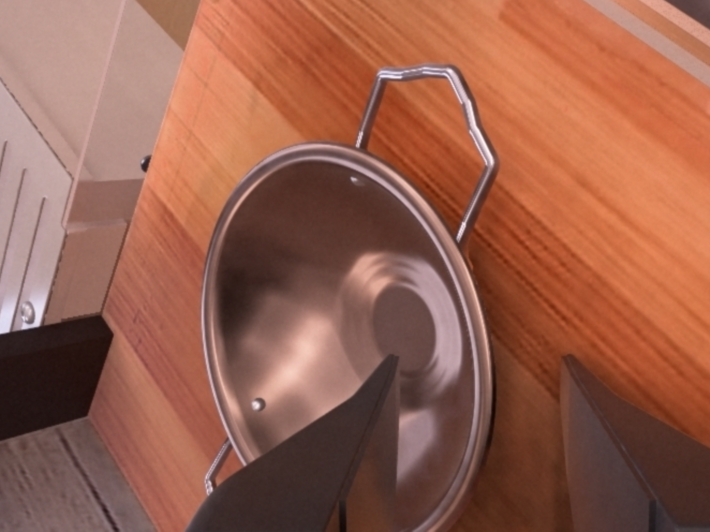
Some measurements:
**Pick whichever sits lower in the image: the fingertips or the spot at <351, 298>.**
The fingertips.

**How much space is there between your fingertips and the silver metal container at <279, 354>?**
7.3 cm.

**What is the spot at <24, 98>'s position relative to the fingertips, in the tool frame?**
16.8 cm to the left, 6.4 cm up and 13.8 cm forward.

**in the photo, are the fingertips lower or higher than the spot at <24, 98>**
Lower.

